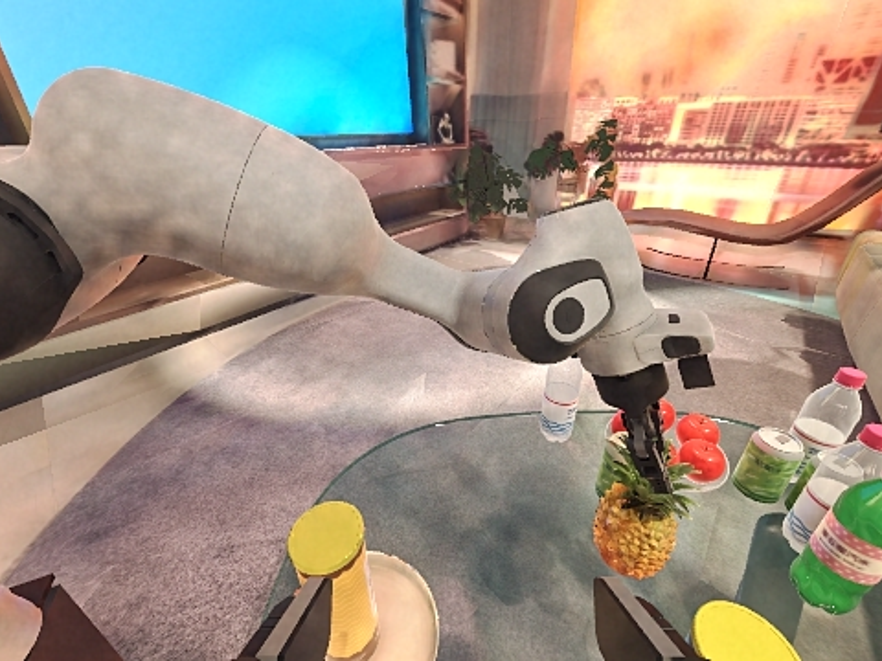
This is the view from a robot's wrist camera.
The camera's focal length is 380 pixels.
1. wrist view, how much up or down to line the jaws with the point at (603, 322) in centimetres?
up 12.1
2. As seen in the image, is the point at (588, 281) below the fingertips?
no
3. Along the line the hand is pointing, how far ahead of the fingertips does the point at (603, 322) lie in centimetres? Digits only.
19.5
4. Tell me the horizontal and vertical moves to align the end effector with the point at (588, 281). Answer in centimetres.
right 11.8 and up 15.5
